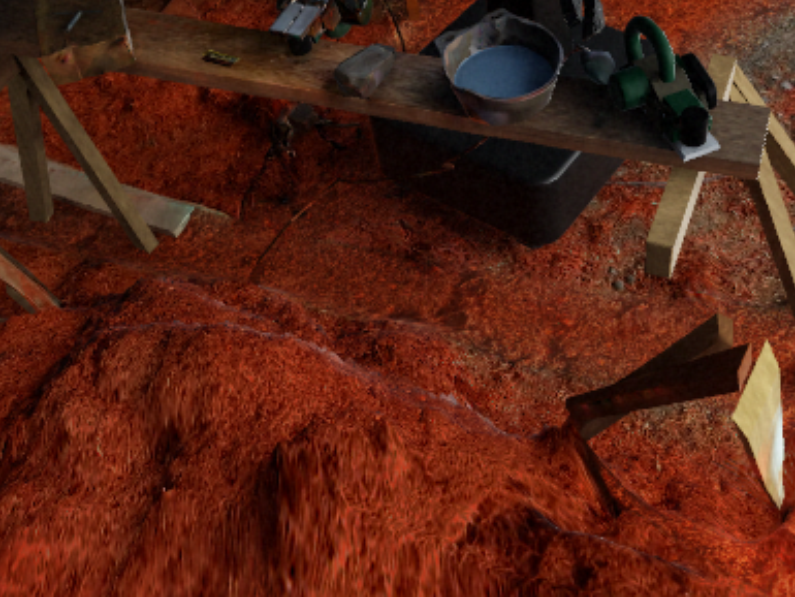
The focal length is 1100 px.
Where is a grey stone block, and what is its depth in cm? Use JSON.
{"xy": [362, 67], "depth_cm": 221.6}
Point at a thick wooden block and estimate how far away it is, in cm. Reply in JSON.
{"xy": [96, 34], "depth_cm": 229.8}
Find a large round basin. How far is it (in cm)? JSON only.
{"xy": [517, 65], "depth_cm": 219.5}
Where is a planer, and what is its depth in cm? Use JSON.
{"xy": [661, 75], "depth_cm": 206.1}
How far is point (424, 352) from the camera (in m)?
2.50
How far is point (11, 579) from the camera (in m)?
2.00
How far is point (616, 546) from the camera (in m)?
2.02
